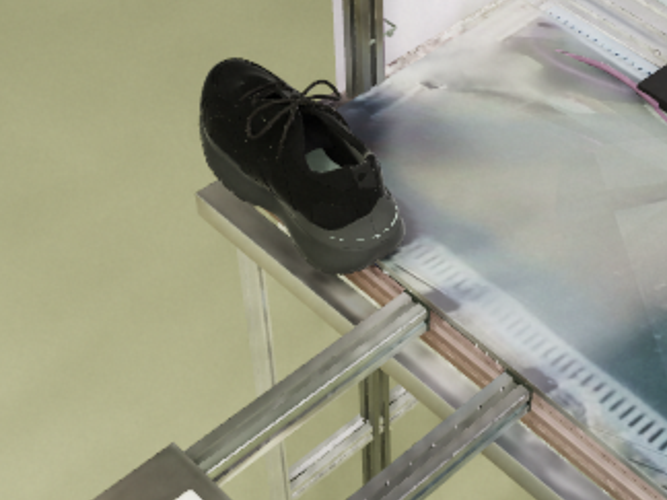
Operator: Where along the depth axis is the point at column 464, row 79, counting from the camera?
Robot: approximately 1.41 m
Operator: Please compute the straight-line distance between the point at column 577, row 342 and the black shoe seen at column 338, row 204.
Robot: approximately 0.24 m
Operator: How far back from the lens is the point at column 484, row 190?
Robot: approximately 1.30 m
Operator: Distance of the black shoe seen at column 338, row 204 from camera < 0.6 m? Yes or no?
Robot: no
